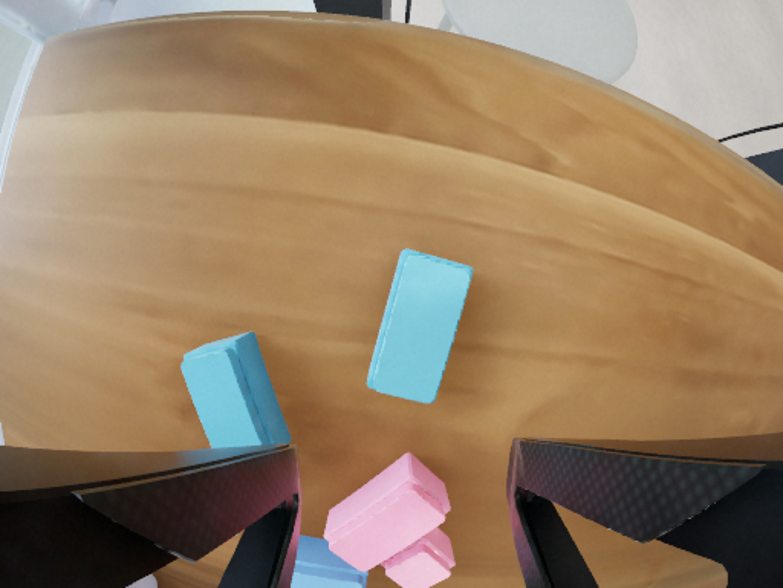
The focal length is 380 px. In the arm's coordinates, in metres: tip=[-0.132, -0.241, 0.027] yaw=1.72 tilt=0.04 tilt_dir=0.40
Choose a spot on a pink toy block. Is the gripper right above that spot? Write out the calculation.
Pink toy block: pixel (358, 524)
Where the gripper would land: (400, 397)
Gap right in the picture ≈ -0.014 m
Gap up in the picture ≈ -0.036 m
Picture right, in the arm's axes = (cos(yaw), sin(yaw)) = (cos(1.72), sin(1.72)) = (-0.149, 0.989)
Picture up, in the arm's axes = (-sin(yaw), cos(yaw)) = (-0.989, -0.149)
Move = gap right × picture right + gap up × picture up = -0.014 × (-0.149, 0.989) + (-0.036) × (-0.989, -0.149) = (0.038, -0.008) m
Goal = tip + move = (-0.132, -0.241) + (0.038, -0.008) = (-0.094, -0.249) m
Distance to move = √(0.038² + (-0.008)²) = 0.039 m
Lined up (within 0.02 m)? 0.039 ≥ 0.02, so no
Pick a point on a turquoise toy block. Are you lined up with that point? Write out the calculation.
Turquoise toy block: pixel (402, 340)
Where the gripper would land: (400, 397)
Gap right in the picture ≈ 0.000 m
Gap up in the picture ≈ 0.023 m
Picture right, in the arm's axes = (cos(yaw), sin(yaw)) = (cos(1.72), sin(1.72)) = (-0.149, 0.989)
Picture up, in the arm's axes = (-sin(yaw), cos(yaw)) = (-0.989, -0.149)
Move = gap right × picture right + gap up × picture up = 0.000 × (-0.149, 0.989) + 0.023 × (-0.989, -0.149) = (-0.023, -0.003) m
Goal = tip + move = (-0.132, -0.241) + (-0.023, -0.003) = (-0.155, -0.244) m
Distance to move = √((-0.023)² + (-0.003)²) = 0.023 m
Lined up (within 0.02 m)? 0.023 ≥ 0.02, so no
